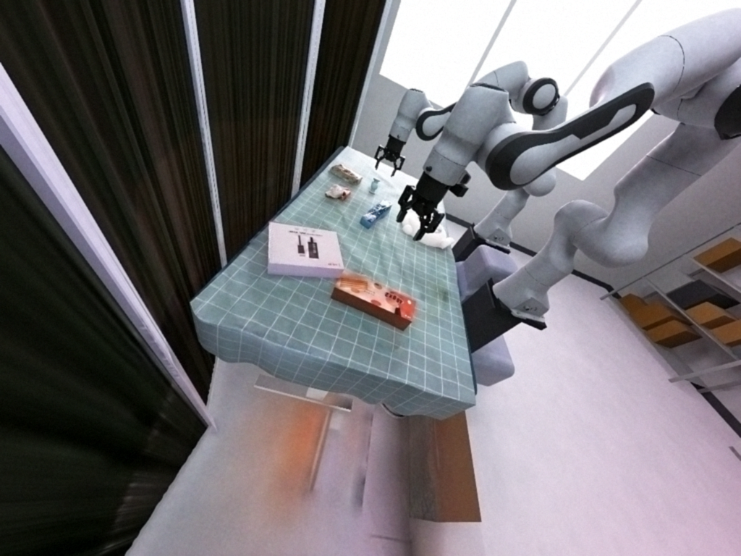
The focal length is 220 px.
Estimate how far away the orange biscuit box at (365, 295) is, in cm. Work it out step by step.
Physical size ≈ 21.8 cm
Edges: (336, 282), (413, 317)
Apparent size = √((413 - 336)² + (317 - 282)²) = 85 px
Distance from the camera = focal length · physical size / apparent size = 220 · 21.8 / 85 = 56.4 cm
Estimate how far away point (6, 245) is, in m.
0.163
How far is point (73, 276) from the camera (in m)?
0.209
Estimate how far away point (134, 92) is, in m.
0.304
